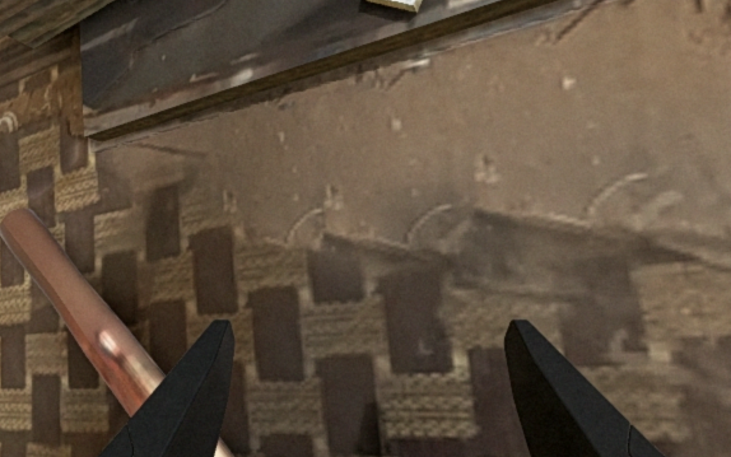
Is the surface at 322,78 further away from the camera than the surface at 43,59?
nope
Compared with the surface at 0,353, is the surface at 675,229 closer to the camera?
yep
Next: the surface at 298,367 or the surface at 101,83, which is closer to the camera? Answer in a sentence.
When the surface at 298,367 and the surface at 101,83 are compared by distance to the camera, the closer is the surface at 298,367.
How much is the distance from the surface at 0,353 to the surface at 322,78? Answer in a sentence.
The estimated distance from the surface at 322,78 to the surface at 0,353 is 12.1 inches.
How far from the camera would you say the surface at 581,124 is? Answer in a sentence.
The estimated depth of the surface at 581,124 from the camera is 7.6 inches.
How far are the surface at 675,229 and the surface at 43,59 from each other? Answer in a sentence.
The Euclidean distance from the surface at 675,229 to the surface at 43,59 measures 16.2 inches.
Could you tell me how far apart the surface at 581,124 and the surface at 101,83 really are? Answer in a sentence.
Taking depth into account, the surface at 581,124 and the surface at 101,83 are 11.0 inches apart.
